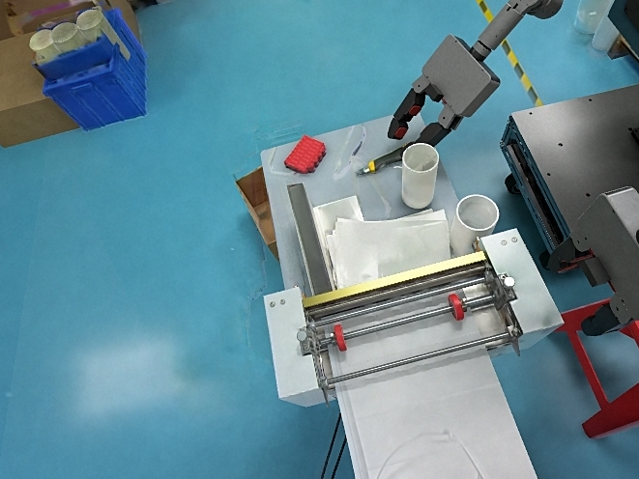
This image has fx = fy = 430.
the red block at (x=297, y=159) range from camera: 123.6 cm.
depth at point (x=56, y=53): 194.8 cm.
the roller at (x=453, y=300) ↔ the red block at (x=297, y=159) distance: 63.3 cm.
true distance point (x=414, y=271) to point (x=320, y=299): 18.8 cm.
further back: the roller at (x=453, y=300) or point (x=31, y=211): Point (x=31, y=211).
